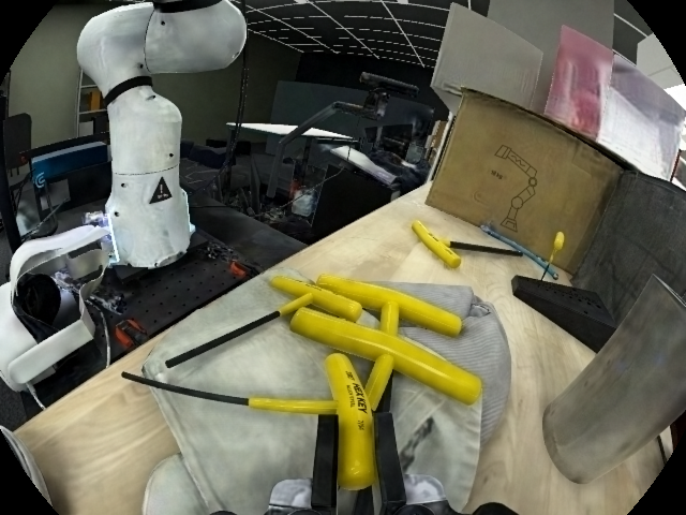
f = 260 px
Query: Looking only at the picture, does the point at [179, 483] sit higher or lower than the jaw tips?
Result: lower
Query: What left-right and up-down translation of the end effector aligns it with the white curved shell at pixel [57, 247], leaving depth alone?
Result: left 35.1cm, up 4.6cm
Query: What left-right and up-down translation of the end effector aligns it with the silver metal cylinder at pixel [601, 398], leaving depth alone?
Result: right 17.8cm, down 3.9cm
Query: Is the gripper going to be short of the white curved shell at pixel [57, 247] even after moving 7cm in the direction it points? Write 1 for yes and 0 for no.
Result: 1
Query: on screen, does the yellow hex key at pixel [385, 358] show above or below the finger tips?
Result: above
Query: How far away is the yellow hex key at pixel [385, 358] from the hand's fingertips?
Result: 6.6cm
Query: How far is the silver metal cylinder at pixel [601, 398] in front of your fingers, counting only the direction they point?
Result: 0.7cm
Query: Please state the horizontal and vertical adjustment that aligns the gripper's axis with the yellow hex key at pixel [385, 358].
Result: right 2.1cm, down 1.4cm
